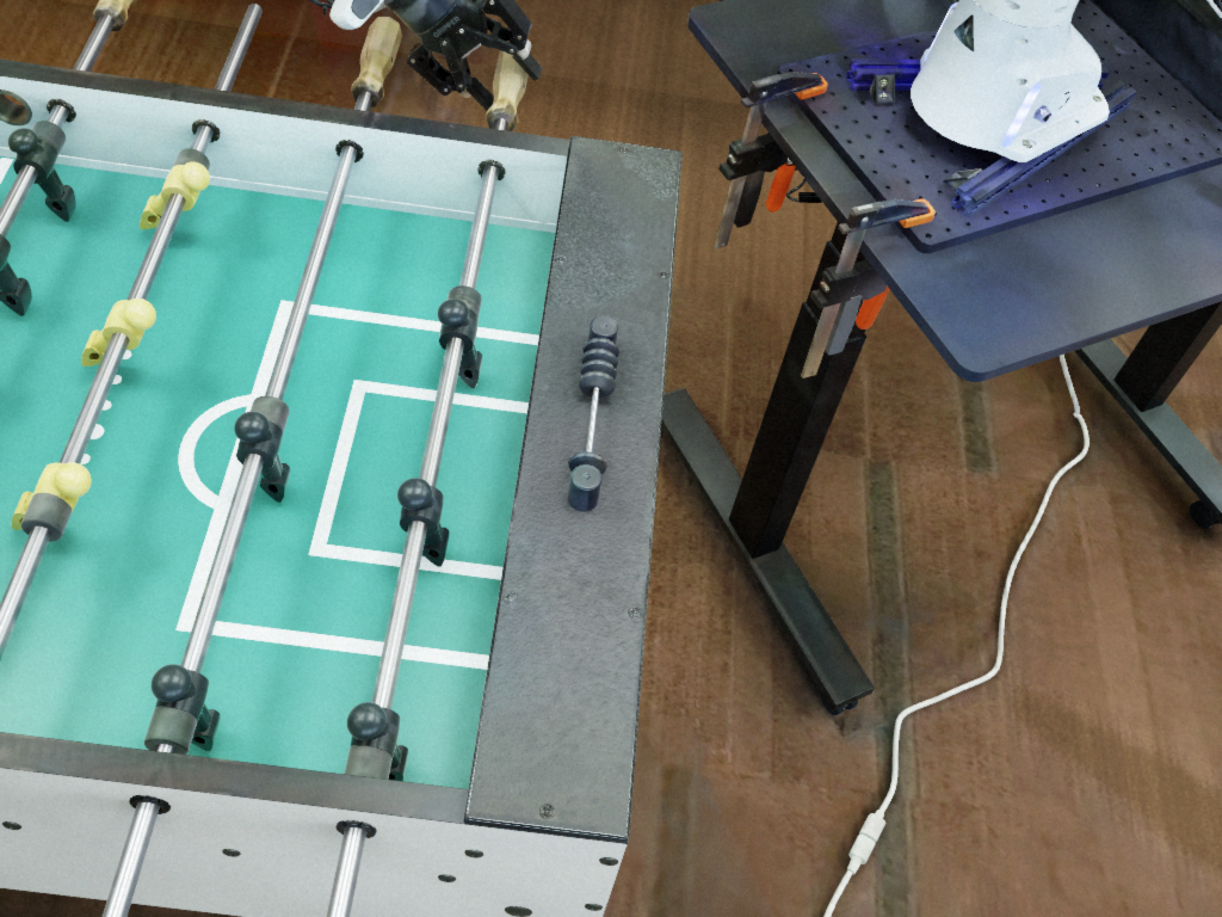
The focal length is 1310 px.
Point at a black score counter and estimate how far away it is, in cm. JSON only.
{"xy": [584, 482], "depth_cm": 105.8}
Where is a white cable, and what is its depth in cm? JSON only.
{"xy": [869, 839], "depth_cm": 181.4}
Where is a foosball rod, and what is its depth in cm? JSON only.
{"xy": [420, 500], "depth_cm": 108.3}
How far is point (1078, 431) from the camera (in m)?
2.314
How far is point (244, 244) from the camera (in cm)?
137.1
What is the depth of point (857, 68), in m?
1.455
